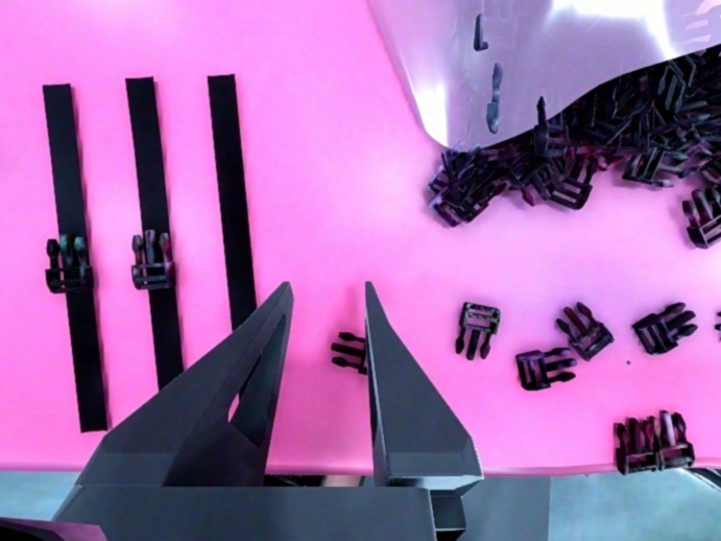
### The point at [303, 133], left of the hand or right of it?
left

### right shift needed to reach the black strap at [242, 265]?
no

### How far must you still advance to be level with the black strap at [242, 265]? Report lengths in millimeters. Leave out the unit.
29

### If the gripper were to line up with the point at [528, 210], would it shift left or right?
right

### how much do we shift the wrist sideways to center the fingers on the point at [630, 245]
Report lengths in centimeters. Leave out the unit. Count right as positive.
19.0

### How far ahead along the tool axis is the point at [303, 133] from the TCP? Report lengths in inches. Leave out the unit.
3.3

